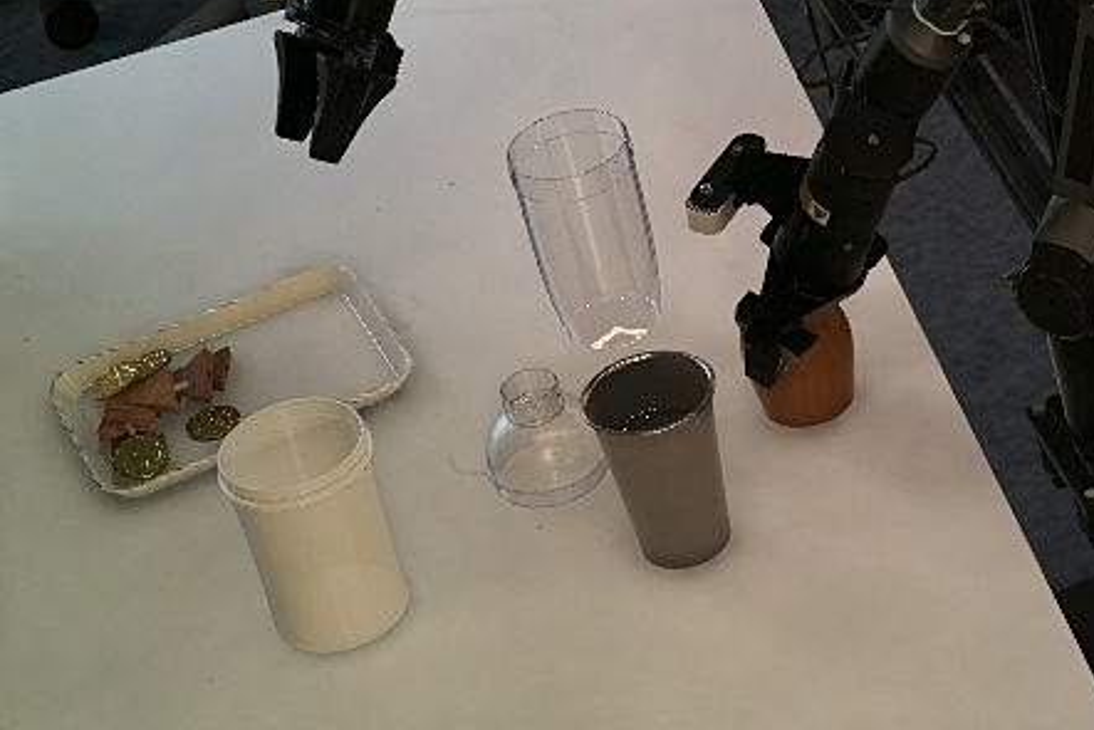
Report the depth value at the clear cup near (x=553, y=181). Reply in plain English.
=> The camera is separated from the clear cup near (x=553, y=181) by 3.37m.
What's the camera depth reading for the white plastic cup near (x=310, y=580)? Reply in plain English.
=> The distance from the camera to the white plastic cup near (x=310, y=580) comes out to 3.21m.
The gold coin near (x=139, y=459) is how far from the clear dome near (x=521, y=454)? Reply in plain English.
=> Between the clear dome near (x=521, y=454) and the gold coin near (x=139, y=459), the distance is 0.30m.
How much length does the grey metal cup near (x=652, y=431) have? Reply in plain English.
=> Measured end to end, the grey metal cup near (x=652, y=431) is approximately 0.14m.
